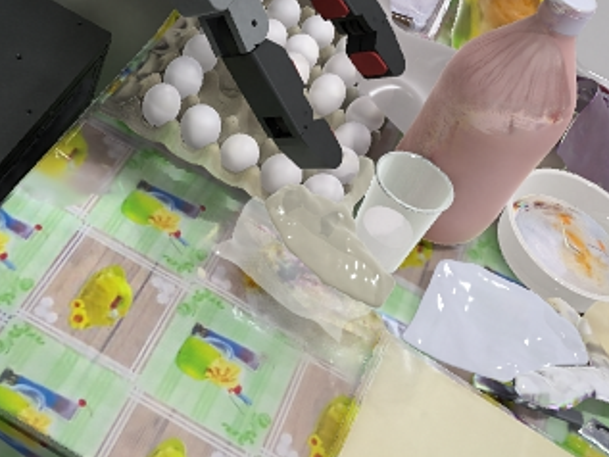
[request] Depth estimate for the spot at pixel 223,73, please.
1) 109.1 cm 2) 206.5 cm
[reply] 1) 109.1 cm
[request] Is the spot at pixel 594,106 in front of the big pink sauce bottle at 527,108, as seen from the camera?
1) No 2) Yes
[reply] 1) No
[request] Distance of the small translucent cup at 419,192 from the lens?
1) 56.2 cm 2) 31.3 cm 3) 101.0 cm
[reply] 3) 101.0 cm
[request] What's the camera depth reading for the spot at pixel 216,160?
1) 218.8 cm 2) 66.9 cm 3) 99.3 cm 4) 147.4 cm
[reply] 3) 99.3 cm
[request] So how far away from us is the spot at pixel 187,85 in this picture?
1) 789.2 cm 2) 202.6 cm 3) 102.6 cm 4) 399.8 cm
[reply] 3) 102.6 cm
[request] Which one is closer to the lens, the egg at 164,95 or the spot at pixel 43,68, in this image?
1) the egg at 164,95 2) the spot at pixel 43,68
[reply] 1) the egg at 164,95
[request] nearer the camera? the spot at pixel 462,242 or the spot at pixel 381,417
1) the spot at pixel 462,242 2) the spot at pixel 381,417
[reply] 2) the spot at pixel 381,417
